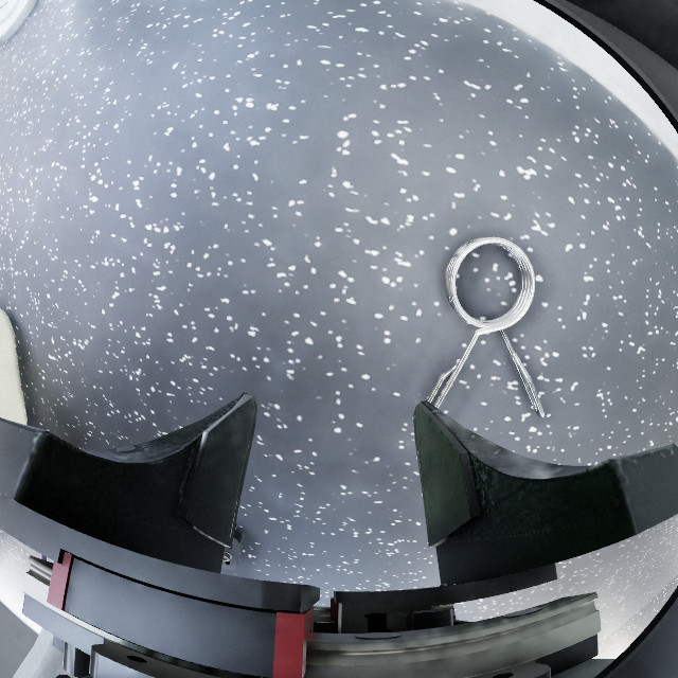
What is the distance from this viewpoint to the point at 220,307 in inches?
8.68

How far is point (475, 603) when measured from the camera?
0.317m

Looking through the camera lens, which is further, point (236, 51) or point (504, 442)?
point (504, 442)

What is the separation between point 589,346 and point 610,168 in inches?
5.61

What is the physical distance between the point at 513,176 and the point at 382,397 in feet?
0.590

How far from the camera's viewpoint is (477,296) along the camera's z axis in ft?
0.676

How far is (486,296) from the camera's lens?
8.09 inches

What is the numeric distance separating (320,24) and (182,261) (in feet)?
0.651

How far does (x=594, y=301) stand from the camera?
199 mm

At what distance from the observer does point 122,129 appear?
18.3cm

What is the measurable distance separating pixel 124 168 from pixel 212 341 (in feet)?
0.510

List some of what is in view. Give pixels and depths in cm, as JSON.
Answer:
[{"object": "silver spring clip", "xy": [521, 301], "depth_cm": 19.3}]

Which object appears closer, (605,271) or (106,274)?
(605,271)

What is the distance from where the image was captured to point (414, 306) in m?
0.211

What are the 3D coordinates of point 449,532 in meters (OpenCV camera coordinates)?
(0.035, 0.062, 0.089)

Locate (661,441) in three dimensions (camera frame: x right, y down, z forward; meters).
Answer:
(0.362, 0.115, 0.231)

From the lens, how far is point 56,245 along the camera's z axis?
0.213 metres
